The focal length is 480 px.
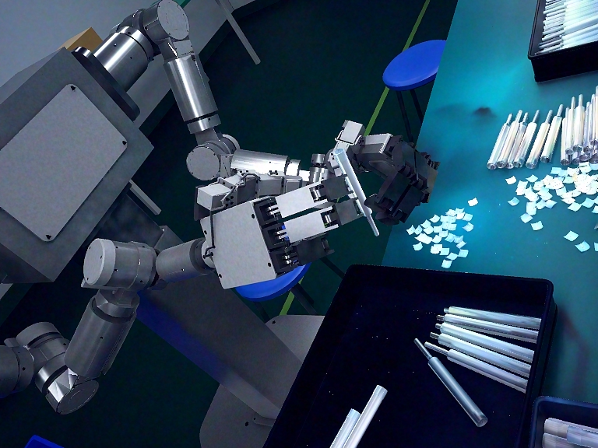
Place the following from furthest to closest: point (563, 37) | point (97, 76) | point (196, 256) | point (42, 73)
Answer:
point (563, 37), point (97, 76), point (42, 73), point (196, 256)

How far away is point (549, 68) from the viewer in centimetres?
96.5

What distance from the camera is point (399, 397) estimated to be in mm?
677

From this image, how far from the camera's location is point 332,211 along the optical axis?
57.5cm

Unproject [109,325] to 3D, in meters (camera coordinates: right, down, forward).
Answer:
(-0.278, 0.149, 0.709)

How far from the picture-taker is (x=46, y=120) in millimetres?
752

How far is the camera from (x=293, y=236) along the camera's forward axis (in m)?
0.54

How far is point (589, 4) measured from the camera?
3.208 feet

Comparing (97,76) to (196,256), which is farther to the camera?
(97,76)

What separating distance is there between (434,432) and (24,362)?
0.60m

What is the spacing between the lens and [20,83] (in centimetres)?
75.0

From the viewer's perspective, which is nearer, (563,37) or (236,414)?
(563,37)

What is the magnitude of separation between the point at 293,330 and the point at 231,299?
0.46m

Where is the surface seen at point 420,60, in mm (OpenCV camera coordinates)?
(513, -695, 2050)

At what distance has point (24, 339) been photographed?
0.80m

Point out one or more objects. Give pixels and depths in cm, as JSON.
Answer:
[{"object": "black tray", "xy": [541, 411], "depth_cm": 53.9}, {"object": "long whitish cylinder", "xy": [485, 369], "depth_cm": 62.8}]

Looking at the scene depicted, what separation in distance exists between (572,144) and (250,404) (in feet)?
3.11

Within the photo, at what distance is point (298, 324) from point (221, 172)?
66.4 cm
